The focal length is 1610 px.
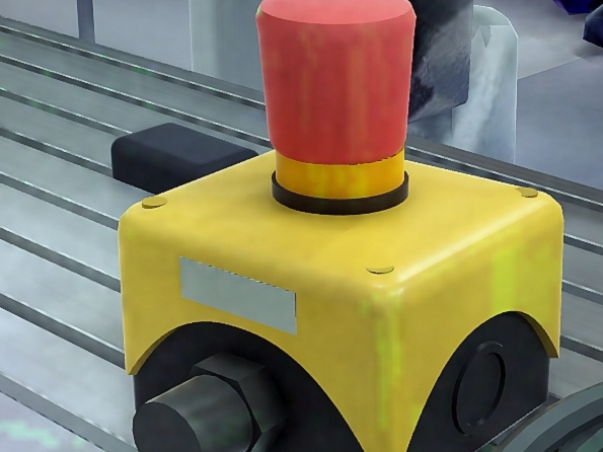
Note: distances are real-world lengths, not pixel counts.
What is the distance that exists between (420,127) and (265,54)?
2106 millimetres

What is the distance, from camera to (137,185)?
0.54 meters

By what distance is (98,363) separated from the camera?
1.371ft

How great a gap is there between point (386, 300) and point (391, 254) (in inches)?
0.57

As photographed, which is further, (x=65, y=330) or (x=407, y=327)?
(x=65, y=330)

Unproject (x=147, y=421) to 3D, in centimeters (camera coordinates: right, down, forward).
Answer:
(-3.3, 4.2, 34.3)

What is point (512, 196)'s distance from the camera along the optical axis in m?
0.37

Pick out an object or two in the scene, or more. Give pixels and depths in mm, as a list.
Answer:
- emergency stop button (341, 295): 329 mm

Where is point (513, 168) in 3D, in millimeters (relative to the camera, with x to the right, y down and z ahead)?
(74, -20, 558)

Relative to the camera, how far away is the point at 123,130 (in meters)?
0.60

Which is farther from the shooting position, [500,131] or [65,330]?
[500,131]

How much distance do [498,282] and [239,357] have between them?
59 millimetres

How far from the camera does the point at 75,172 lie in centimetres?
55.8

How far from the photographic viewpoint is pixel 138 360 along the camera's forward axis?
0.38 m

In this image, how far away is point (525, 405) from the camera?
0.38 metres

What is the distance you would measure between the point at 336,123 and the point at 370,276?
0.04 m

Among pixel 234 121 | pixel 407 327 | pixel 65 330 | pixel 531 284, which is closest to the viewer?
pixel 407 327

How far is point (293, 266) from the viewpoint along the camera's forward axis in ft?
1.10
